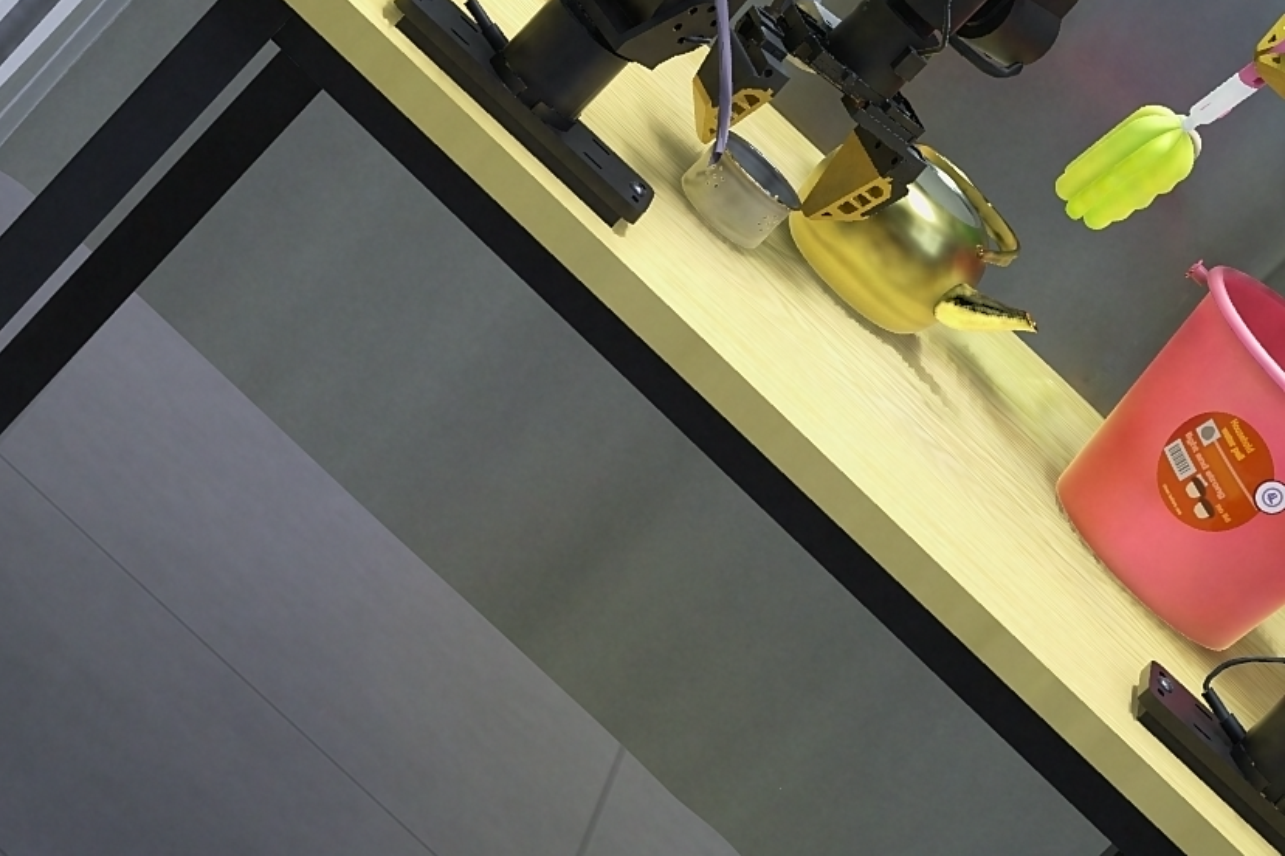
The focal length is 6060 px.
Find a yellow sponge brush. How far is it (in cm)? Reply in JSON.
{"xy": [1167, 154], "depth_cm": 395.7}
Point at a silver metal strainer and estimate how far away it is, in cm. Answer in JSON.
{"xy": [740, 203], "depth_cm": 383.3}
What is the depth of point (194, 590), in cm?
492.5
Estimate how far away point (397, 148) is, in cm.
371.0
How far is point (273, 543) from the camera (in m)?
5.140
